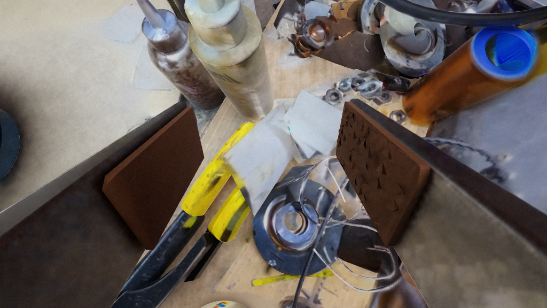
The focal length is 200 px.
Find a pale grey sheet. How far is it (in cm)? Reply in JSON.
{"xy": [309, 132], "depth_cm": 19.8}
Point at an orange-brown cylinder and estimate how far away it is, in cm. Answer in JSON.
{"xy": [437, 88], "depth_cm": 16.9}
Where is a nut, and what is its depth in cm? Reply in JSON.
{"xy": [385, 95], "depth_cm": 21.7}
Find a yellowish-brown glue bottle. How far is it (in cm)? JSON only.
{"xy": [237, 80], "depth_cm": 13.3}
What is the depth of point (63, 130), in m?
0.241
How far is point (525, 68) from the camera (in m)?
0.131
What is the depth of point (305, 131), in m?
0.198
